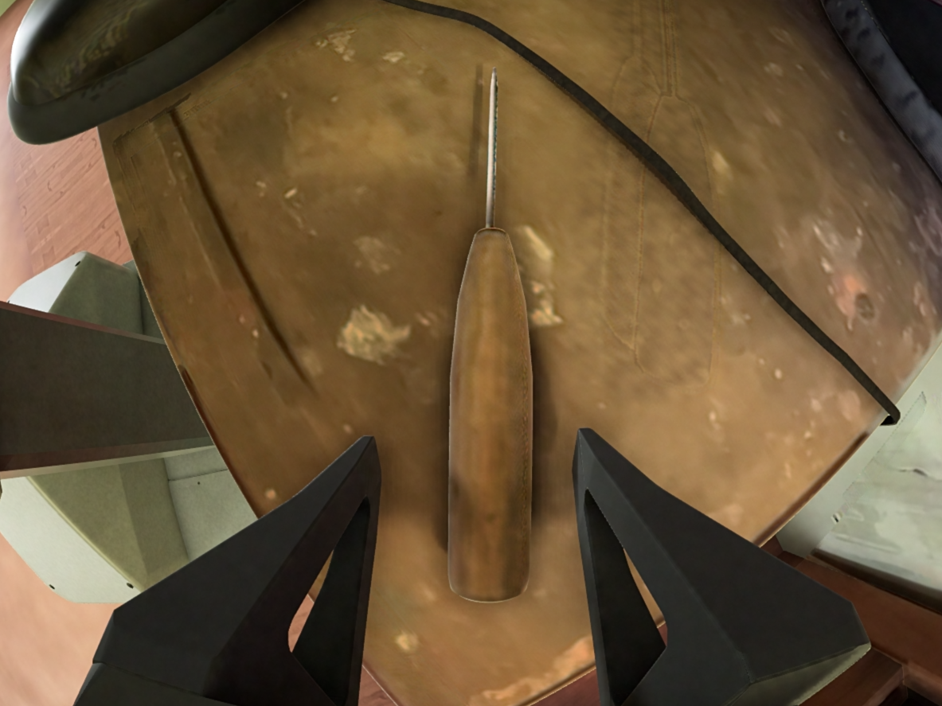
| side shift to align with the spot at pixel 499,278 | 0.006 meters to the right. |
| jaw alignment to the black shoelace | 0.010 meters to the left and 0.109 meters up. |
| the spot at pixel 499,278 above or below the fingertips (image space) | Above. |
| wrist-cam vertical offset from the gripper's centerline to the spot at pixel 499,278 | 0.036 meters up. |
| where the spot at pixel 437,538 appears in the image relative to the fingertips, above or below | Below. |
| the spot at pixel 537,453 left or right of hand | Right. |
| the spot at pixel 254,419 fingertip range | 0.066 meters. |
